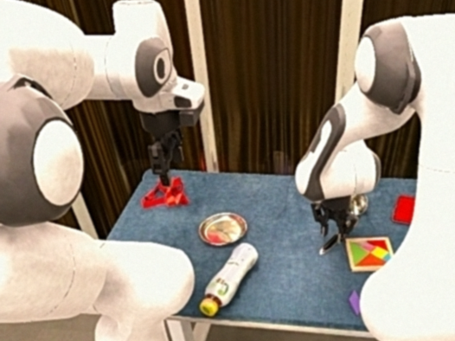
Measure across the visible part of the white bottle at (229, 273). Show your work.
Real size: about 5.2 cm
Edges: (222, 268), (240, 280)
Apparent size = sqrt((240 - 222)^2 + (280 - 268)^2) = 22 px
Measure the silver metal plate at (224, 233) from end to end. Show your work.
Real size: about 13.5 cm
Edges: (198, 228), (246, 228)
Apparent size = 246 - 198 = 48 px
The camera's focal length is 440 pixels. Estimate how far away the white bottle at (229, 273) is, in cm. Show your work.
Depth = focal length * real size / apparent size = 440 * 5.2 / 22 = 104.0 cm
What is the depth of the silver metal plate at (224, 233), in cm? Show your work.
Depth = focal length * real size / apparent size = 440 * 13.5 / 48 = 123.8 cm
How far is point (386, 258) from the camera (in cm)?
114.7
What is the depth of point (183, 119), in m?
0.797
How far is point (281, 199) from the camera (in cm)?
136.2
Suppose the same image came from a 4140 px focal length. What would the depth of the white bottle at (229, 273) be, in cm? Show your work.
Depth = focal length * real size / apparent size = 4140 * 5.2 / 22 = 978.5 cm
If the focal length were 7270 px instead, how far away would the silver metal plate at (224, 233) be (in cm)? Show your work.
Depth = focal length * real size / apparent size = 7270 * 13.5 / 48 = 2044.7 cm
